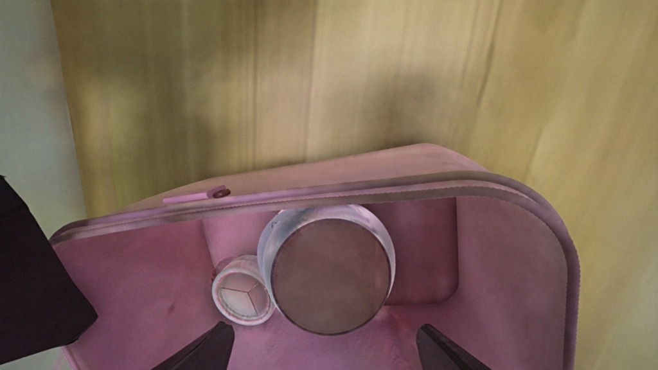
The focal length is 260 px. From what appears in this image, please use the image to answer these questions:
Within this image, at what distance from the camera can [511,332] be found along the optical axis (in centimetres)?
10.4

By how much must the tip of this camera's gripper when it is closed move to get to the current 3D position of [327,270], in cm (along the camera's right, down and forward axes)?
(0.2, -1.7, 1.5)

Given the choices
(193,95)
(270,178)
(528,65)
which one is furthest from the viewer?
(193,95)

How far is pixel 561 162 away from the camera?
0.150m

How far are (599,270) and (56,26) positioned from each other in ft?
1.306

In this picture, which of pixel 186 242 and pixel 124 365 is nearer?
pixel 124 365

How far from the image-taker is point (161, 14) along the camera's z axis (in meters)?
0.165

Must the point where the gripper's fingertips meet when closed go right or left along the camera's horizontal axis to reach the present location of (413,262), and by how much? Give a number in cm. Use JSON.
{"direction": "right", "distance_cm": 6.1}

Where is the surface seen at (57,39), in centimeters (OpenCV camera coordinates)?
(-19.2, -10.3, 18.1)

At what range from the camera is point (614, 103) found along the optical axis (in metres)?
0.138

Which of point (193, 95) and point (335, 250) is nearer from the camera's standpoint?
point (335, 250)

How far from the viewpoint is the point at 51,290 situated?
0.302 feet

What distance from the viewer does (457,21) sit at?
14.0 cm

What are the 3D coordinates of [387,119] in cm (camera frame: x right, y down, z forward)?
(3.7, -4.1, 15.9)

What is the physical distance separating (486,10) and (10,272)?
22.3 cm

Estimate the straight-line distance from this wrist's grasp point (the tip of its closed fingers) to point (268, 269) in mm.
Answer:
37

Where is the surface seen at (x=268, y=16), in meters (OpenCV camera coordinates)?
(-0.036, -0.102, 0.155)

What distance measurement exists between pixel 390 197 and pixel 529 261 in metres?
0.056

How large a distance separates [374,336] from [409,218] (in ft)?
0.257

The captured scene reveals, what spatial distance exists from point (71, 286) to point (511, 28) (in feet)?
0.775

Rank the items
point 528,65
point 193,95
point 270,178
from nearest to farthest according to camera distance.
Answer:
point 270,178 < point 528,65 < point 193,95

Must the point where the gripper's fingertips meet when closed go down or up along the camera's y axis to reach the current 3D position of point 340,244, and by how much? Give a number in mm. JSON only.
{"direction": "up", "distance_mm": 30}

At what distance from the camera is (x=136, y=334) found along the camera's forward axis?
0.137 meters

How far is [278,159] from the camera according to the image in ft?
0.582

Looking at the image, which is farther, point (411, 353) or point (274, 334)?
point (274, 334)

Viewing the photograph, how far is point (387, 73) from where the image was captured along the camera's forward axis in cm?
15.2

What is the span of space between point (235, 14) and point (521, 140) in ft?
0.617
